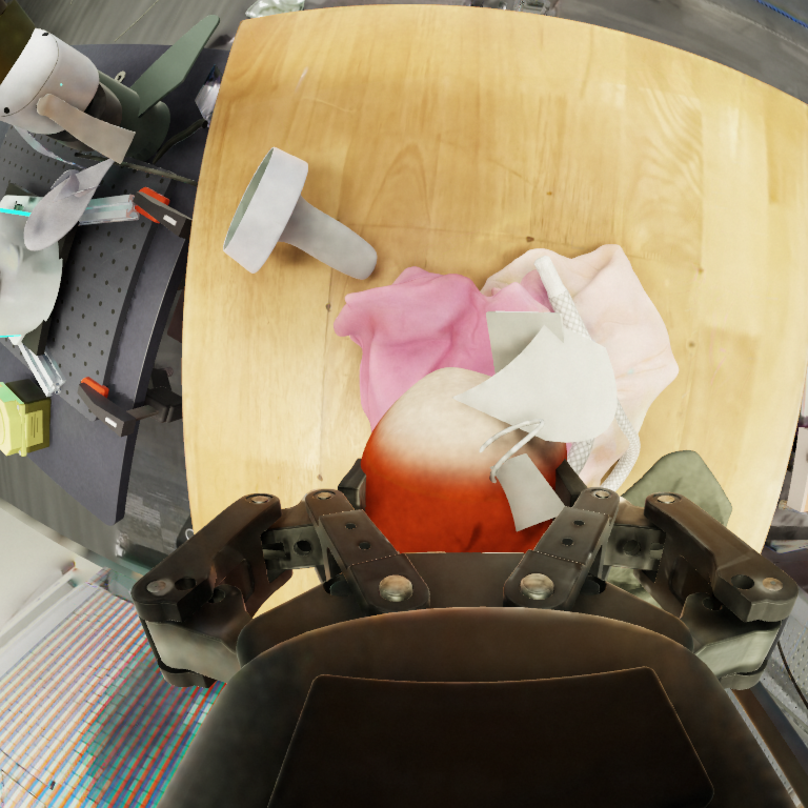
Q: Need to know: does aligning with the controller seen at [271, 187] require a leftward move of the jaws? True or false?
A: true
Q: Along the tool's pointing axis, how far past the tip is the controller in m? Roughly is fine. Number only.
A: 0.08
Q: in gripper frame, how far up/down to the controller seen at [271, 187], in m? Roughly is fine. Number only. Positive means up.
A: 0.15
